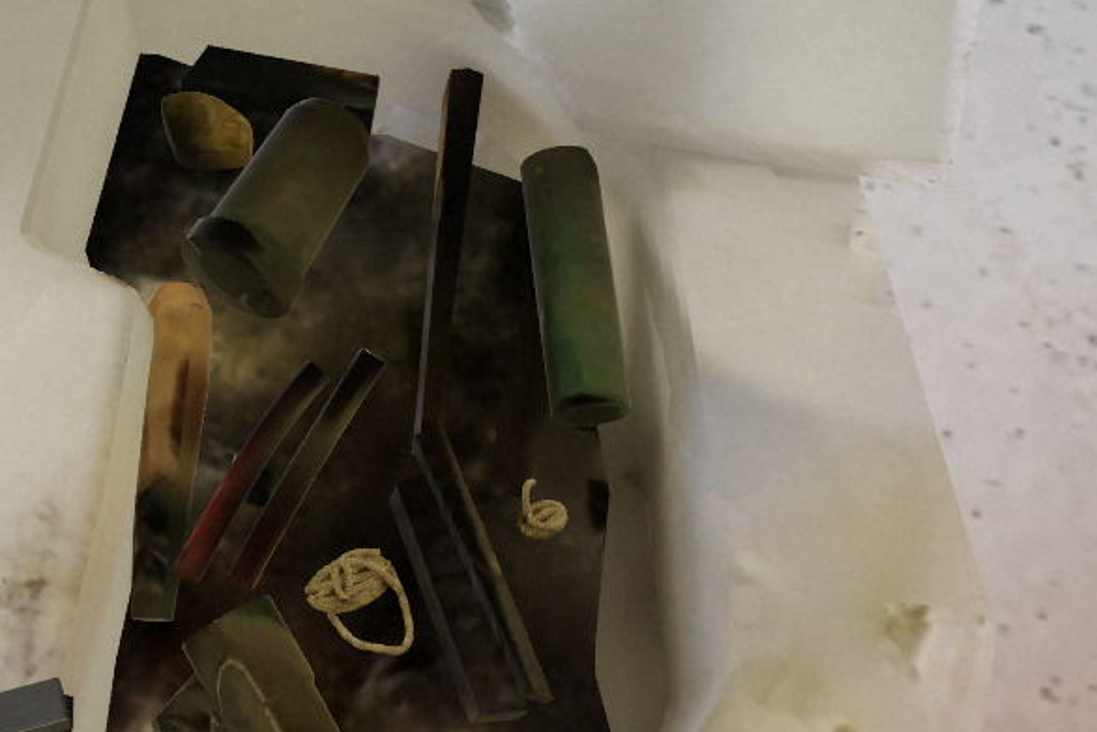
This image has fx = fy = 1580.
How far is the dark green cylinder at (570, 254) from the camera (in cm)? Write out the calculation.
True size ~ 12.9 cm
Edges: (557, 146), (592, 424)
Size in pixels = sqrt((592 - 557)**2 + (424 - 146)**2) = 280 px
Distance from the camera = focal length * true size / size in pixels = 1580 * 12.9 / 280 = 72.8 cm
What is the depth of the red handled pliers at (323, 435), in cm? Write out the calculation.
True size ~ 11.7 cm
Edges: (236, 585), (372, 353)
Size in pixels = sqrt((372 - 236)**2 + (585 - 353)**2) = 269 px
Distance from the camera = focal length * true size / size in pixels = 1580 * 11.7 / 269 = 68.7 cm
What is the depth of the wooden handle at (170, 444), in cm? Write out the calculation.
True size ~ 14.8 cm
Edges: (160, 621), (181, 282)
Size in pixels = sqrt((181 - 160)**2 + (621 - 282)**2) = 340 px
Distance from the camera = focal length * true size / size in pixels = 1580 * 14.8 / 340 = 68.8 cm
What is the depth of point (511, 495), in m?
0.711
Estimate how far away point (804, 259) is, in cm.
68.3
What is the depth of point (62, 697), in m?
0.432
